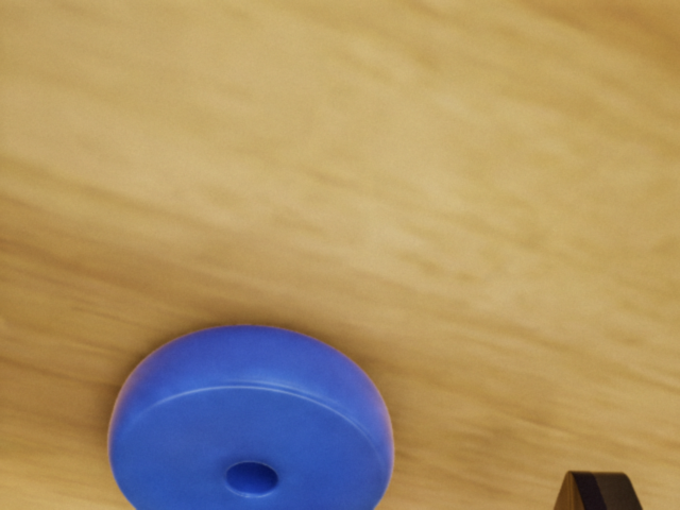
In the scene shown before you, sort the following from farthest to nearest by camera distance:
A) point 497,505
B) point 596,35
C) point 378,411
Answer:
point 497,505 → point 378,411 → point 596,35

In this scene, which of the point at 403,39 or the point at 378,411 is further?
the point at 378,411

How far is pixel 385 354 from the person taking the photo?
0.090 m

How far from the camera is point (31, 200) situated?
7.6 cm

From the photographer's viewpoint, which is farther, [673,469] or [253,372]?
[673,469]

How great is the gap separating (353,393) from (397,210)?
0.024m

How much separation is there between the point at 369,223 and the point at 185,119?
0.024 meters

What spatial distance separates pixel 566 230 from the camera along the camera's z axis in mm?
78

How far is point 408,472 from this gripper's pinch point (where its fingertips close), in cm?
2.8

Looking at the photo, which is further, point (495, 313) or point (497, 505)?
point (497, 505)

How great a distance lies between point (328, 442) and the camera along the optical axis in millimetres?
84

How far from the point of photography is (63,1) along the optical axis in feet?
0.207

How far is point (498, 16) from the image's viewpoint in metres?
0.064

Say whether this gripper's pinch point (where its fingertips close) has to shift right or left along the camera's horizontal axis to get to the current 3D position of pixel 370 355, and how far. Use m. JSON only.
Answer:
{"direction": "right", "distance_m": 0.019}

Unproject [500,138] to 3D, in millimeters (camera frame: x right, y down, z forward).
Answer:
(17, -12, 71)

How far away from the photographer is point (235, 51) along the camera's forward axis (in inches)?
2.59

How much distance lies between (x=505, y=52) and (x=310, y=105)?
0.80 inches

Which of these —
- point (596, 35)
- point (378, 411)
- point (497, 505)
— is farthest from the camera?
point (497, 505)

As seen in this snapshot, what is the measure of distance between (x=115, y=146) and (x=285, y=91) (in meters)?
0.020

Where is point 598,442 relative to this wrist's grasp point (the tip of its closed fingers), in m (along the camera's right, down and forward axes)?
(0.054, 0.002, 0.003)

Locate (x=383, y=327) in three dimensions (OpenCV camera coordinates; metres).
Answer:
(0.006, 0.010, 0.087)

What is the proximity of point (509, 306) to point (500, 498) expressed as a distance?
41 mm

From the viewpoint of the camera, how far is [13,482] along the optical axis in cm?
10.6

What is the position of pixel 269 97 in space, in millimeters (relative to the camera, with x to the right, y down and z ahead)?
(-7, -16, 69)

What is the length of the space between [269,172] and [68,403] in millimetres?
49

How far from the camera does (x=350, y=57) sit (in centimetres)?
6.6
